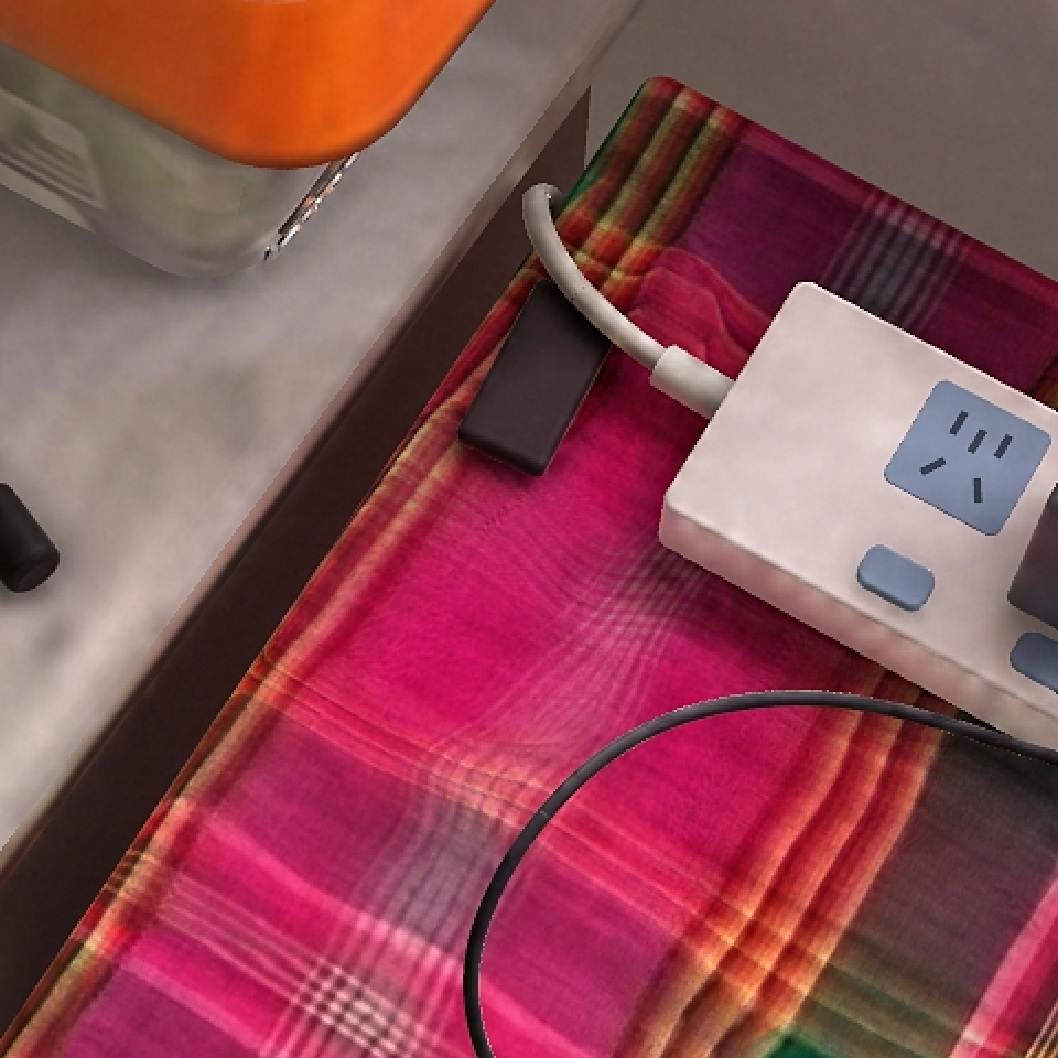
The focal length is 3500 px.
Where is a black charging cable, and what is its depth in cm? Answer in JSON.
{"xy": [829, 702], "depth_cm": 82.8}
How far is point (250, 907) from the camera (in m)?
0.88
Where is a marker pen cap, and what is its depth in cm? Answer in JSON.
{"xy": [16, 543], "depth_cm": 90.0}
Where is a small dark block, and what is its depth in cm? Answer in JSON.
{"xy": [545, 351], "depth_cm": 92.7}
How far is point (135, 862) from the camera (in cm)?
88.6
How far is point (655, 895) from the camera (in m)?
0.88
